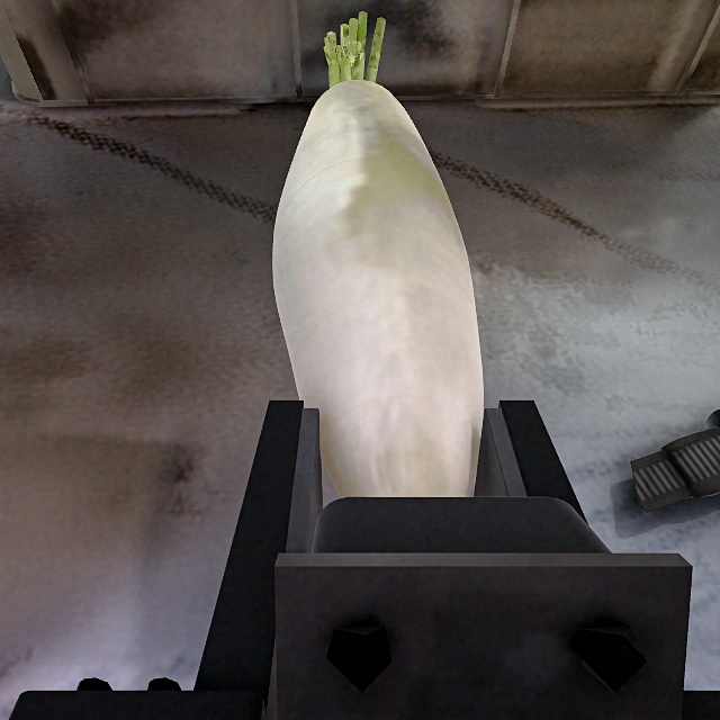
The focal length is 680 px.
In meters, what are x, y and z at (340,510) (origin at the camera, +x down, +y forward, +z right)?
(0.013, 0.058, -0.002)

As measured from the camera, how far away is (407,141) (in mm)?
194

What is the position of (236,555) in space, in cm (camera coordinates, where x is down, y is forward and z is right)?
(2.8, 9.7, -1.8)

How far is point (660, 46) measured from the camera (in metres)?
0.34

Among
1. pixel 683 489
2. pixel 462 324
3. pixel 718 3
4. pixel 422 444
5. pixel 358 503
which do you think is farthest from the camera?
pixel 718 3

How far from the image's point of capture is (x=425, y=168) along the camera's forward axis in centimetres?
18.6

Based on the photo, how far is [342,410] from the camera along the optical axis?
4.95 inches

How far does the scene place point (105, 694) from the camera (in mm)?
74

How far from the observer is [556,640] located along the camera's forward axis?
0.145 feet

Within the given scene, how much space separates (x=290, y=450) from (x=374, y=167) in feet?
0.28

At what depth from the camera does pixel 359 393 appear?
0.411ft

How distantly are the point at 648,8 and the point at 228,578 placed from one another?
34.7 cm

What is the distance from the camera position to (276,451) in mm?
116

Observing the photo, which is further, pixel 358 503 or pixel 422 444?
pixel 422 444

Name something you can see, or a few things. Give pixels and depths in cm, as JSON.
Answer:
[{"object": "white radish", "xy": [366, 300], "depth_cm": 13.8}]

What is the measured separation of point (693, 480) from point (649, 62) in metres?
0.24

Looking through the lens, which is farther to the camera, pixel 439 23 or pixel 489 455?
pixel 439 23

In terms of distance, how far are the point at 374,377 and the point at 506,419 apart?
26mm
